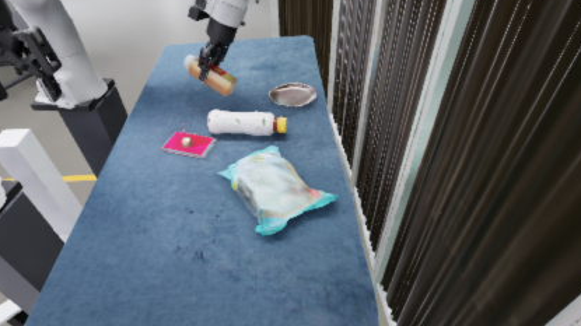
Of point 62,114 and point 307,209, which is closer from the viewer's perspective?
point 307,209

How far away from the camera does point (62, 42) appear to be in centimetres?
95.4

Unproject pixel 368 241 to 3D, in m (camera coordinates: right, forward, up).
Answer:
(0.303, 1.376, -0.312)

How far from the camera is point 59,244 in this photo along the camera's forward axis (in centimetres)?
90.7

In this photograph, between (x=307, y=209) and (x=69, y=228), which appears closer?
(x=307, y=209)

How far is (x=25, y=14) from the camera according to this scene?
2.848 feet

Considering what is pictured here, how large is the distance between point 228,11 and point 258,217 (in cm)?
50.5

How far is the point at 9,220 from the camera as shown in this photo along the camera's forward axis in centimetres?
75.0

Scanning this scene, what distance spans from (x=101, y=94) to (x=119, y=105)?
0.336 ft

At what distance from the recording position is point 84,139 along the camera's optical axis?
1.15m

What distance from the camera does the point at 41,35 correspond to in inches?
17.89

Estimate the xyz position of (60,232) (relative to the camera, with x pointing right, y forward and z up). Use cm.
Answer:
(-78.8, 112.0, -24.0)

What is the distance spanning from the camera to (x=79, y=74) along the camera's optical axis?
1.02 metres

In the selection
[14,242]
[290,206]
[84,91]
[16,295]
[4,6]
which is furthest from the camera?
[84,91]

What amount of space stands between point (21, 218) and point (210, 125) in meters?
0.51

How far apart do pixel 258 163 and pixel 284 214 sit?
0.15m

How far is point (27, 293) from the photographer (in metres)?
0.85
